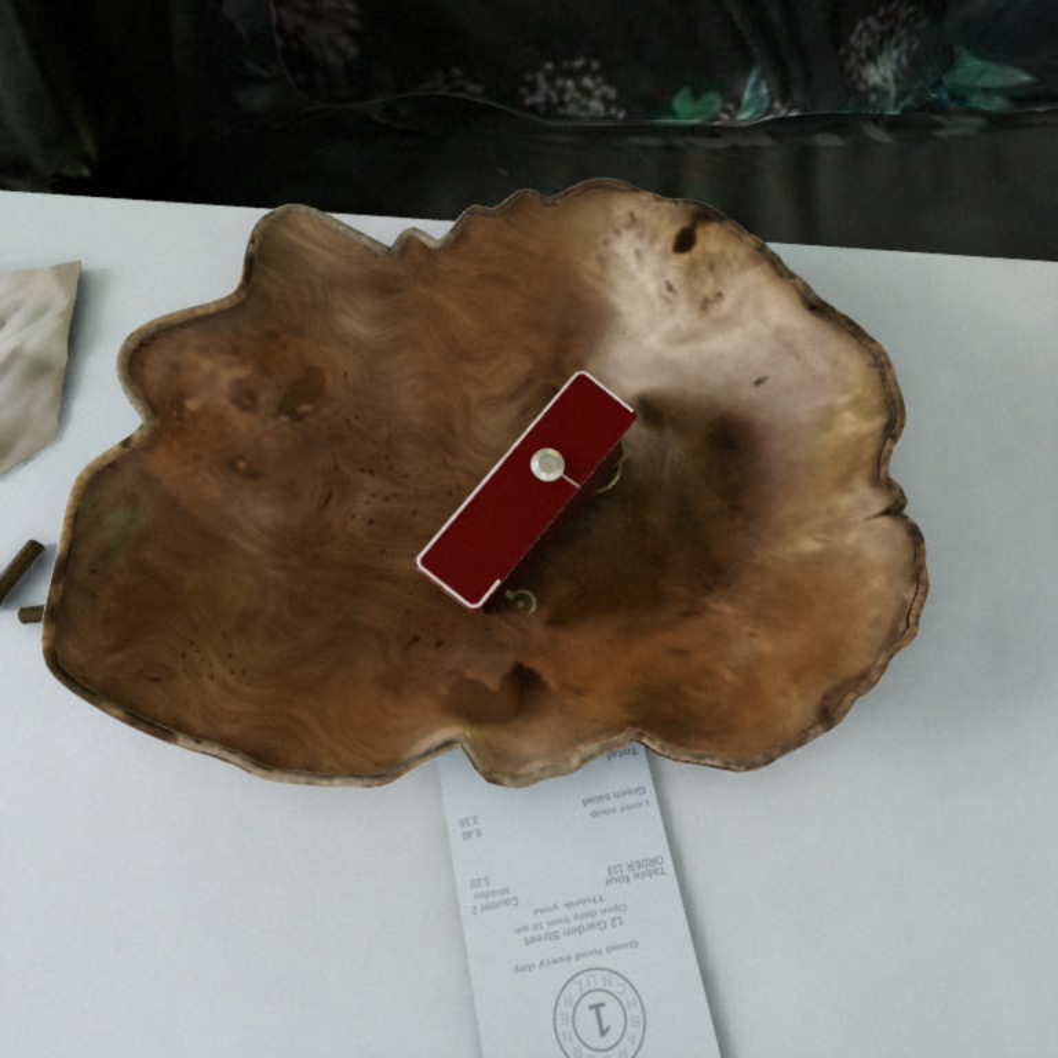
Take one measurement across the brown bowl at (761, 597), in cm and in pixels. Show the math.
True size ~ 30.4 cm
Opposite edges: (63, 517), (891, 459)
Size in pixels = sqrt((891 - 63)**2 + (517 - 459)**2) = 830 px
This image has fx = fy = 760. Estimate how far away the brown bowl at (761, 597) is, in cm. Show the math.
Depth = focal length * true size / size in pixels = 760 * 30.4 / 830 = 27.8 cm
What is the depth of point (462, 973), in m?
0.270
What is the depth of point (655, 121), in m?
0.651
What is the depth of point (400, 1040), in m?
0.264
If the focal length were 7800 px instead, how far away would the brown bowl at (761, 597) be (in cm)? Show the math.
Depth = focal length * true size / size in pixels = 7800 * 30.4 / 830 = 285.7 cm
